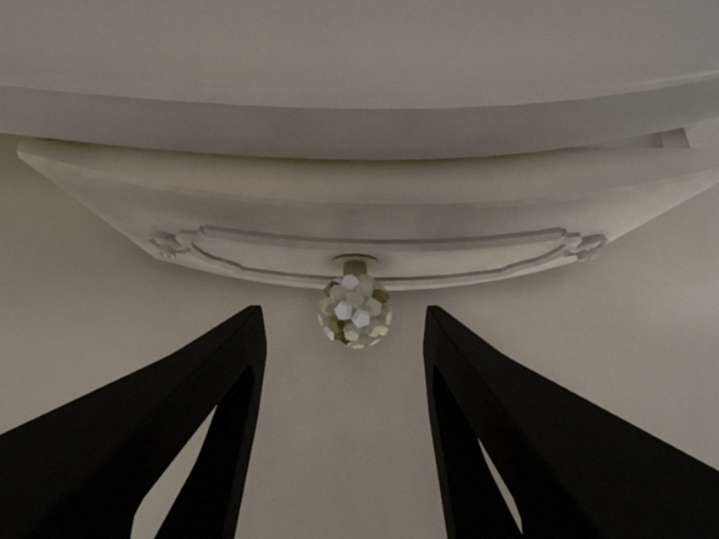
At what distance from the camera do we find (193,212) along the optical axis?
0.110 meters

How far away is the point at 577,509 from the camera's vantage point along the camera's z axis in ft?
0.126

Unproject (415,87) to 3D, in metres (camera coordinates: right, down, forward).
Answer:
(0.010, -0.033, 0.081)

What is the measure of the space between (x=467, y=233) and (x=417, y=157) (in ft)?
0.090

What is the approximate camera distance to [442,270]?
14.7 cm

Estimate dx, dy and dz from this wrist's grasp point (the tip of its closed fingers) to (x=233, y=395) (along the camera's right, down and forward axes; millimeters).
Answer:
(-23, 13, -14)

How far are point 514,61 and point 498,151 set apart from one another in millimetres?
17

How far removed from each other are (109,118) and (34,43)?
19 mm

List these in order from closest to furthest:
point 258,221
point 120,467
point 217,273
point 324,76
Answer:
point 120,467, point 324,76, point 258,221, point 217,273

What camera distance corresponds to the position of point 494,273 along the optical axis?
15.3 cm

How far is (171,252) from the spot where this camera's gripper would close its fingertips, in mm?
62

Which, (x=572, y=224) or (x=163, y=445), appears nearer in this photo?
(x=163, y=445)

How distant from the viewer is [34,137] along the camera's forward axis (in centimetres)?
10.6

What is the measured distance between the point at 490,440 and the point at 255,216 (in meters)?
0.071

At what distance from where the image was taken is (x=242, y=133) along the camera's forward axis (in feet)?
0.284

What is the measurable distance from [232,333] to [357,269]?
0.053 m

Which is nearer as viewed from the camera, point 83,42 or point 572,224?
point 83,42

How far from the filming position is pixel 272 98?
81 mm

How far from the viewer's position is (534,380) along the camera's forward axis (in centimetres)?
6.4

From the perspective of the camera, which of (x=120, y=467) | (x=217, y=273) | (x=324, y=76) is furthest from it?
(x=217, y=273)

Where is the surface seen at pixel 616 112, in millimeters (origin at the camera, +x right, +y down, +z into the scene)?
(49, -30, 85)

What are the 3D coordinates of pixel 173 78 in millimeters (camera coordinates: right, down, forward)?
(-34, -35, 81)

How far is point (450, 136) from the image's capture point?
0.282 ft

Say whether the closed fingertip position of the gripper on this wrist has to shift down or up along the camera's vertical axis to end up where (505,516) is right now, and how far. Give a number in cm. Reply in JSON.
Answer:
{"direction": "down", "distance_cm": 3.1}

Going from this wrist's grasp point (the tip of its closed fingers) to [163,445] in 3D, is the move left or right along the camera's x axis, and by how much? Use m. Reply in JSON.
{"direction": "left", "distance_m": 0.022}

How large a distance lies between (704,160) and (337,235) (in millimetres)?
85

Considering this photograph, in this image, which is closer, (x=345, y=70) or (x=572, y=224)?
(x=345, y=70)
